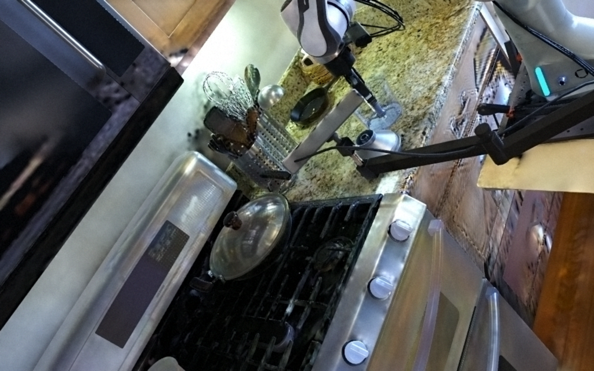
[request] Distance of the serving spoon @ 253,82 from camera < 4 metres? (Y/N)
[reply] Y
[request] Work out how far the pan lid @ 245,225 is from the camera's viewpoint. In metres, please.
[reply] It's roughly 1.34 metres from the lens.
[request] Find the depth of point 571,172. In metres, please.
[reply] It's about 0.99 metres away.
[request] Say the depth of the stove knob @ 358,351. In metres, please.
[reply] Maybe 1.00 metres.
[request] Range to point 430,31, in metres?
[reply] Maybe 1.62 metres.
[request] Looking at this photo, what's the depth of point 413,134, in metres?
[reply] Looks like 1.35 metres.
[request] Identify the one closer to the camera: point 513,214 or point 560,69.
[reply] Pretty sure it's point 560,69.
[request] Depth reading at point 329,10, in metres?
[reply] It's roughly 1.18 metres from the lens.
